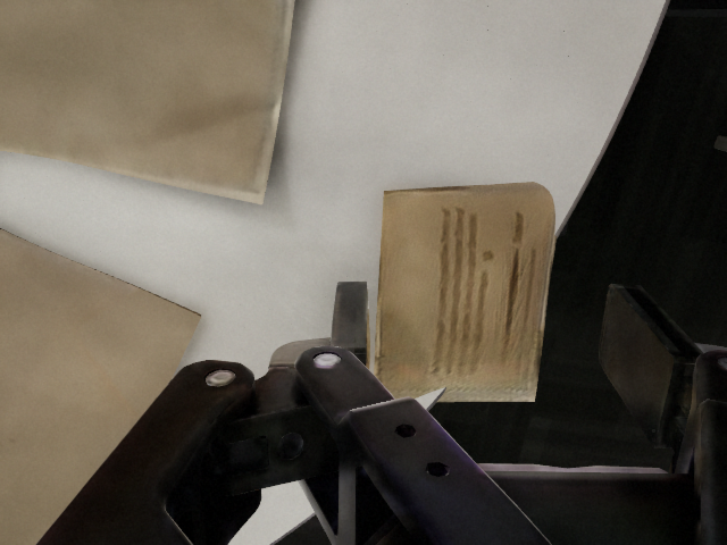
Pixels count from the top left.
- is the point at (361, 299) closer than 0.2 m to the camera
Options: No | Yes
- Yes
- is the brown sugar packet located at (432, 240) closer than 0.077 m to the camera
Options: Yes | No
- No
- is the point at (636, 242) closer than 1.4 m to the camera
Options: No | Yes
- Yes
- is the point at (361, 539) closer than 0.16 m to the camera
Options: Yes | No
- Yes
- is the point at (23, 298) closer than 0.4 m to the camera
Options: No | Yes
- Yes
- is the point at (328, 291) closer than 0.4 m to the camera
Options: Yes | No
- Yes
